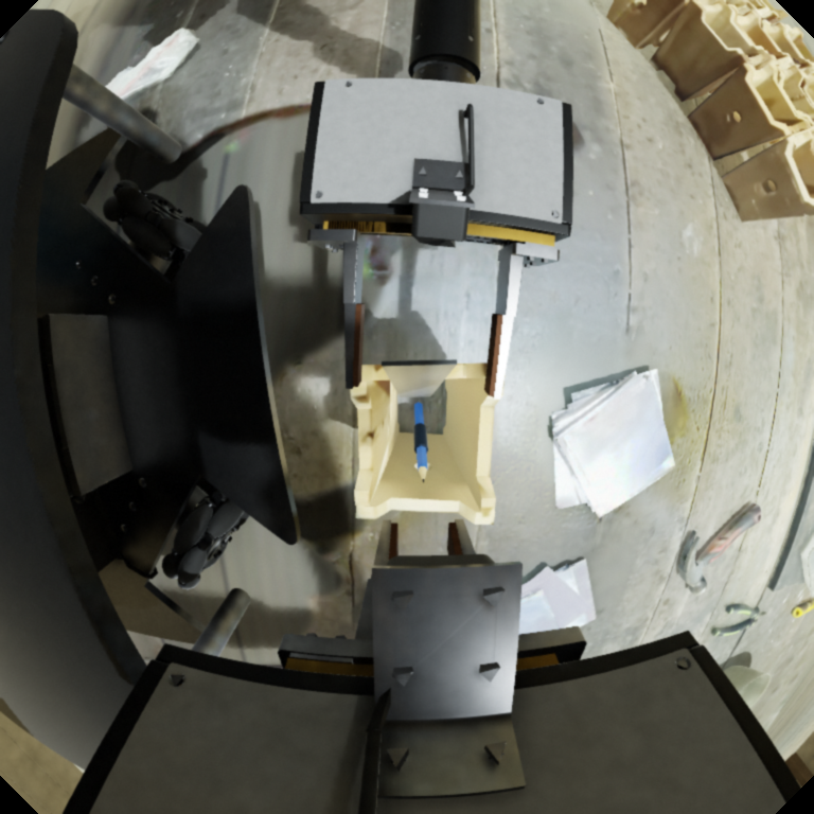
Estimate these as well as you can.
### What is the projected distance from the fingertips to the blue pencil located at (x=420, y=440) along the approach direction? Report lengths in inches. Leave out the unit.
6.3

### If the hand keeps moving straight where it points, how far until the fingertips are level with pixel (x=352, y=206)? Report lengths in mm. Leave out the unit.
43

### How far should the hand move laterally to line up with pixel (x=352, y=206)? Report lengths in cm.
3.5 to the left

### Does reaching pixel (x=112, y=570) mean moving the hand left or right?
left

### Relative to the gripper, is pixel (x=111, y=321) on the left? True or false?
true

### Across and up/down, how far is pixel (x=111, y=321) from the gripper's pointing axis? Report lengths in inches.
9.9 to the left, 4.2 up

